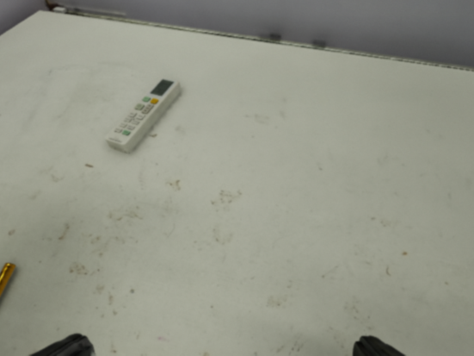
[INFO] the white remote control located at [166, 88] from gripper fingertips: 425 mm
[INFO] sideways move to pixel [111, 134]: 177 mm left
[INFO] end effector lateral offset to pixel [141, 114]: 144 mm left
[INFO] pixel [162, 82] left/right of gripper: Left
[INFO] gripper approach offset of pixel [141, 114]: 351 mm
